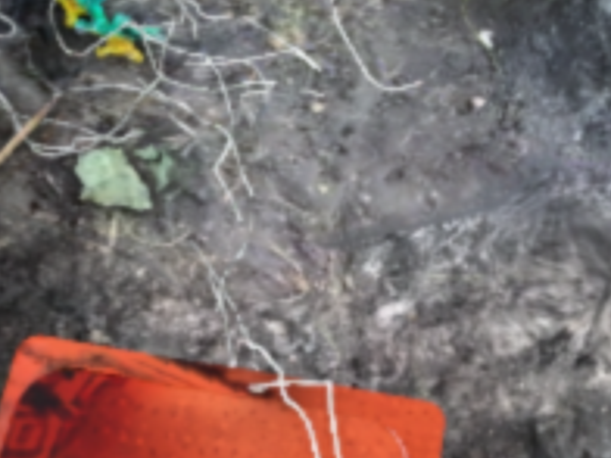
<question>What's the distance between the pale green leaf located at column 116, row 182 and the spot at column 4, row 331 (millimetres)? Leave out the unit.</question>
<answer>196</answer>
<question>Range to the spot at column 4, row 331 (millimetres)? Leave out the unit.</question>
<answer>1054</answer>
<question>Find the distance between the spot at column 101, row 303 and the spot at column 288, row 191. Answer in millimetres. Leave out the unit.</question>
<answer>235</answer>
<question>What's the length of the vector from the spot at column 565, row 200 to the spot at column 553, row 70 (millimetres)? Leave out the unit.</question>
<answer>162</answer>
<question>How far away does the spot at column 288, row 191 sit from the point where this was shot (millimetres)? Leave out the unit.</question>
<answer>1129</answer>
